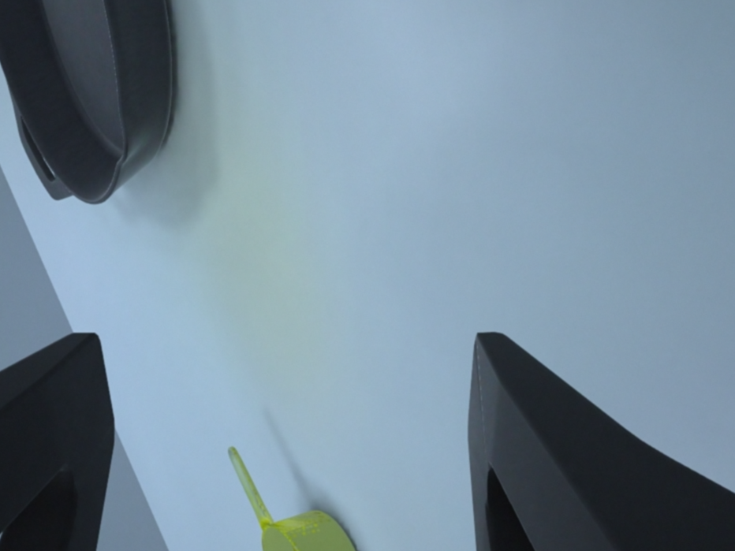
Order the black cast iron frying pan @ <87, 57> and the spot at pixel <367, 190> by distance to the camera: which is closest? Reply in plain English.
The spot at pixel <367, 190> is nearer.
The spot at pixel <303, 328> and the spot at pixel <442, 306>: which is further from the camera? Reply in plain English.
The spot at pixel <303, 328> is the more distant one.
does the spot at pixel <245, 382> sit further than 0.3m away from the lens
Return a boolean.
true
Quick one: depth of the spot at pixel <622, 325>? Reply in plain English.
About 0.251m.
